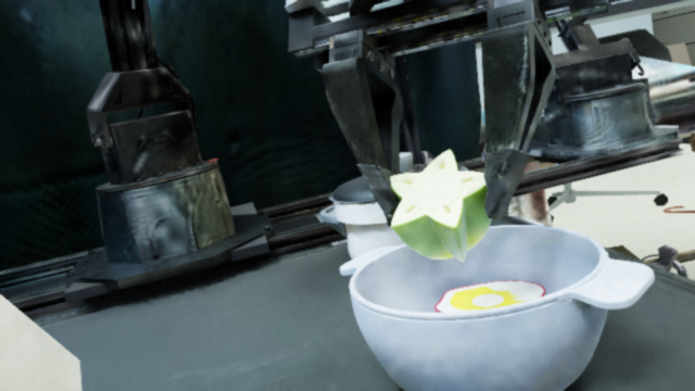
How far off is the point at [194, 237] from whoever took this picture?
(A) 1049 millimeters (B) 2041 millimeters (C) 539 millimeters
C
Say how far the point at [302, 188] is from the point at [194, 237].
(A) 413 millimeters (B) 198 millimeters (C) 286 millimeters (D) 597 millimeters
C
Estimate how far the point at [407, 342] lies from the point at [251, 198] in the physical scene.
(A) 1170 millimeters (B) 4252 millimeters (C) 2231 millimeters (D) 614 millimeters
D
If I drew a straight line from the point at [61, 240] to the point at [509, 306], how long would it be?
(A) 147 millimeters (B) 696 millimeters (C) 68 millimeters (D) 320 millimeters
B
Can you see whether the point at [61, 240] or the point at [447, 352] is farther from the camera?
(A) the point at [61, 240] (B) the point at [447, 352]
A
